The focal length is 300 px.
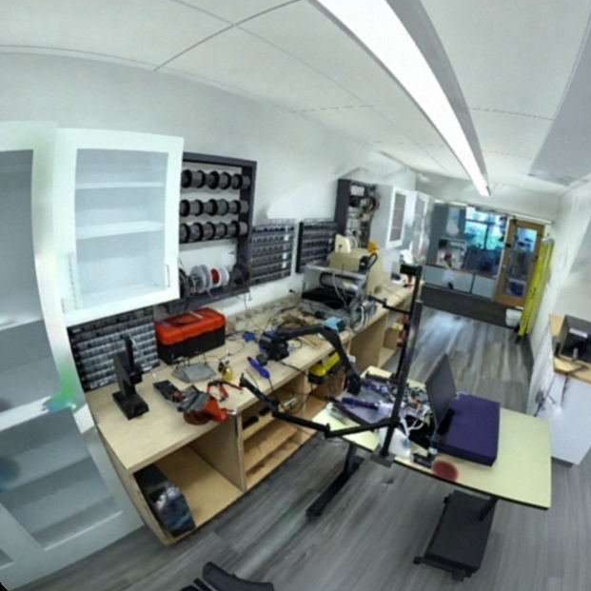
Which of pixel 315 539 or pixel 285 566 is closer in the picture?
pixel 285 566

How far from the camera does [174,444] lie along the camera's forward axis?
1125mm

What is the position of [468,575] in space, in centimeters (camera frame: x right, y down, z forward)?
(95.1, 167.2, 102.3)

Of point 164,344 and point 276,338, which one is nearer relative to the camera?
point 276,338

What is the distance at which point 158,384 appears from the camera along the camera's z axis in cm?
142.6

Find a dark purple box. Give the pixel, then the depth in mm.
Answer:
[456,430], 1135 mm

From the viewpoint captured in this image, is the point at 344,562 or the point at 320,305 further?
the point at 320,305

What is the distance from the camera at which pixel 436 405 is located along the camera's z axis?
1.162m

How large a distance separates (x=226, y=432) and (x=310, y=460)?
0.947 meters

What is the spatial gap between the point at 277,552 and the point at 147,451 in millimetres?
1078

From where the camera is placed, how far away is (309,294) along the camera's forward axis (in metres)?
2.601

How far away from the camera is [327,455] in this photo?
7.288 feet

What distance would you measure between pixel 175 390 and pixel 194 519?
35.86 inches

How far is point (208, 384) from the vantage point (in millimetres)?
1545

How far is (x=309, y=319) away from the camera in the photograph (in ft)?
8.284

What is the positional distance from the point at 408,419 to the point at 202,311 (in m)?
1.416

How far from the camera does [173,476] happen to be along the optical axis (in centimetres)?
172.4

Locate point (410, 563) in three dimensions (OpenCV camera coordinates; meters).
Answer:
(0.651, 1.663, 1.249)
